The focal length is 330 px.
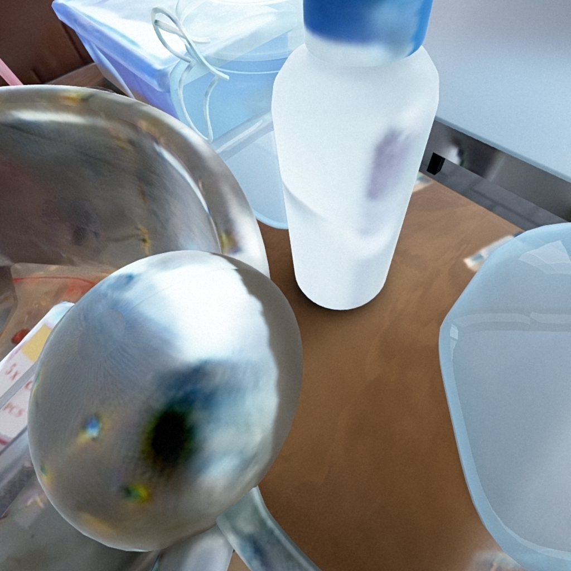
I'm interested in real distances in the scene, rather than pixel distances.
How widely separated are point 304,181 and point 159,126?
0.061m

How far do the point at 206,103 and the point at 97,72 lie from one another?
31.6cm

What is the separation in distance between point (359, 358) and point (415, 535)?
0.077m

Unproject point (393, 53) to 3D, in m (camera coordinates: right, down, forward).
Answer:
(0.028, -0.060, 0.085)

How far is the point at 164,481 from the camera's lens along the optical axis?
52 millimetres

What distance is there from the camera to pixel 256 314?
0.064 meters

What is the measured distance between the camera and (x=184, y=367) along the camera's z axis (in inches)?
2.17

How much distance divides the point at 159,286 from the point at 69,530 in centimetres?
15.4

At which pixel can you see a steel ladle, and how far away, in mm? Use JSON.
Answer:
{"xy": [174, 445], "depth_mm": 52}

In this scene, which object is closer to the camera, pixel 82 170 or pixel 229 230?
pixel 229 230

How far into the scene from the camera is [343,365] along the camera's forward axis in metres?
0.174

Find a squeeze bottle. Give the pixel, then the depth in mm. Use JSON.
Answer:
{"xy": [345, 225], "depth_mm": 125}

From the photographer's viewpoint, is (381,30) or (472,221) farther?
(472,221)

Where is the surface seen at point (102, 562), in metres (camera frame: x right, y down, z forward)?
(-0.077, 0.117, 0.139)

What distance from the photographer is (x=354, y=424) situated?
0.522ft

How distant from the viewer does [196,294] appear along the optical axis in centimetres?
6.3

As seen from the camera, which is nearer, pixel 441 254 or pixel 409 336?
pixel 409 336

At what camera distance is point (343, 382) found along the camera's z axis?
0.170 metres

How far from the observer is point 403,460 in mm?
149
